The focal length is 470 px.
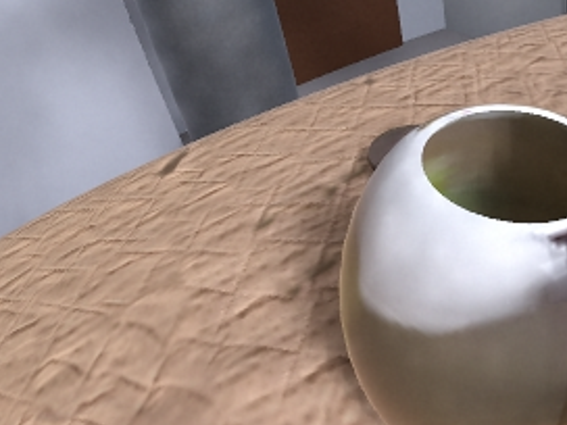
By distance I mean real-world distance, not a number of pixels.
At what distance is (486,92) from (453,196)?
0.495 ft

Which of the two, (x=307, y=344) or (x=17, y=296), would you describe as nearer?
(x=307, y=344)

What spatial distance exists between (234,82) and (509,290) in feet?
1.593

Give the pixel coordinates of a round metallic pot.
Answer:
[530,211]

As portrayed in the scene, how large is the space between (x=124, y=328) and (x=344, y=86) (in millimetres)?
204

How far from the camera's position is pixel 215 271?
0.200 metres

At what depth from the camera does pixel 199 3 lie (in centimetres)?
45.9

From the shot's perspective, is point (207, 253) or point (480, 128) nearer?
point (480, 128)

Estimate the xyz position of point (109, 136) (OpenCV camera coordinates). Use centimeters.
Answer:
(-61.3, -27.7, 159.5)

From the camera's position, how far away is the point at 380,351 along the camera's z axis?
0.095 meters

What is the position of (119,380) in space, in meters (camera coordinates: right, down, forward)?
(-0.063, 0.063, 0.165)

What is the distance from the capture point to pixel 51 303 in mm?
211

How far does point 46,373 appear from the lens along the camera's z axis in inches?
6.87

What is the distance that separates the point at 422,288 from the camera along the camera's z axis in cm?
8.3

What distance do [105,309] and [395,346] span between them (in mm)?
149

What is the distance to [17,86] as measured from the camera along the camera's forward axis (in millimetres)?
1355

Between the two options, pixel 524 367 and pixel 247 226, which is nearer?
pixel 524 367

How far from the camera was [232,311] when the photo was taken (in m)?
0.182
